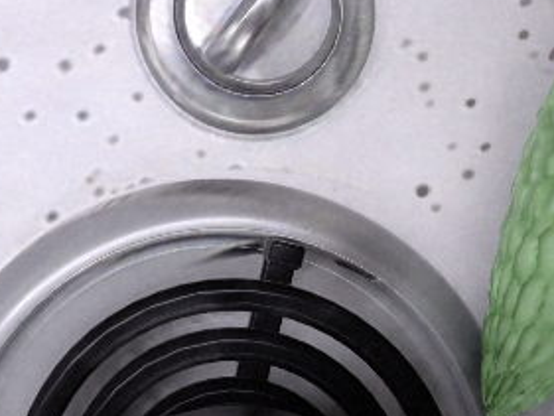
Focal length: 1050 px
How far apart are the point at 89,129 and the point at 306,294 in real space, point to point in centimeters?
around 6 cm
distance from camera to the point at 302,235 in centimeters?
around 22 cm
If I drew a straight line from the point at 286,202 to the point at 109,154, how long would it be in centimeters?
around 4 cm
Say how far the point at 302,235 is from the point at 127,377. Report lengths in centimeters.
around 5 cm
